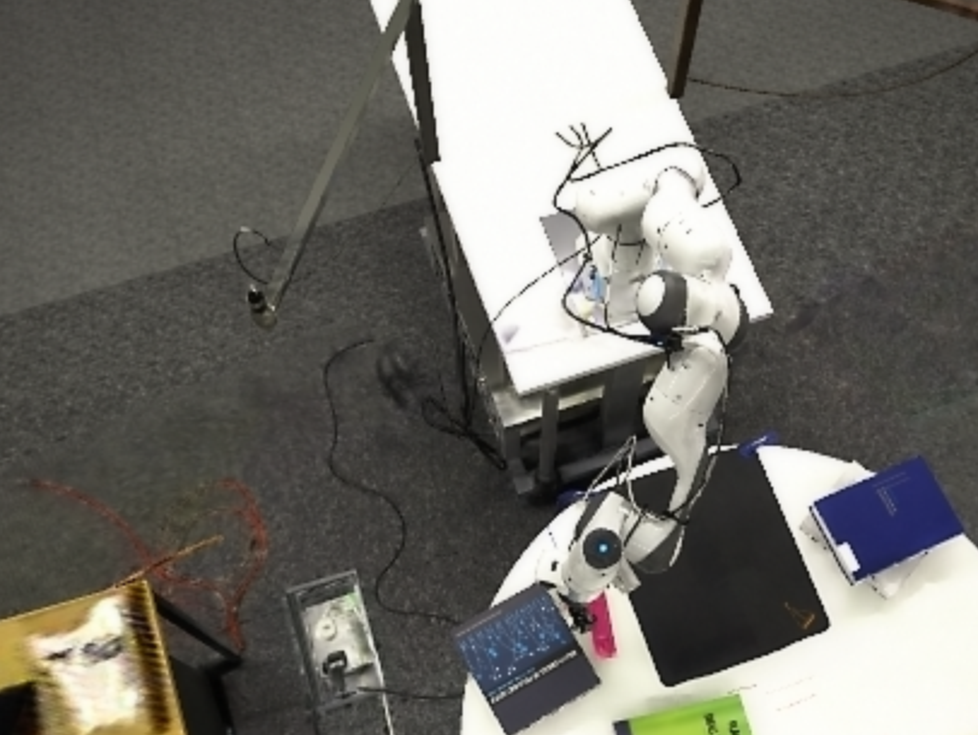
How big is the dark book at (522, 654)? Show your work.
Real size ≈ 23.9 cm
Edges: (493, 605), (556, 712)
Size in pixels = √((556 - 493)² + (712 - 605)²) = 124 px
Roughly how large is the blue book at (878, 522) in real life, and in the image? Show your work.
Real size ≈ 26.5 cm
Edges: (828, 545), (943, 493)
Size in pixels = √((943 - 828)² + (545 - 493)²) = 126 px
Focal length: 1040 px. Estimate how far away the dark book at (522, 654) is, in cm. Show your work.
Distance from the camera = focal length × real size / size in pixels = 1040 × 23.9 / 124 = 200.5 cm
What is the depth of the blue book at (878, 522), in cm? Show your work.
Distance from the camera = focal length × real size / size in pixels = 1040 × 26.5 / 126 = 218.7 cm
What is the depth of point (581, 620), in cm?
196.9
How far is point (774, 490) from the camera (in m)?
2.20
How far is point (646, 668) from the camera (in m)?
2.06
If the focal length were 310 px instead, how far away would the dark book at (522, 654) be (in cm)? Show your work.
Distance from the camera = focal length × real size / size in pixels = 310 × 23.9 / 124 = 59.8 cm
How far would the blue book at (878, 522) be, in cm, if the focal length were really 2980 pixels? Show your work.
Distance from the camera = focal length × real size / size in pixels = 2980 × 26.5 / 126 = 626.7 cm
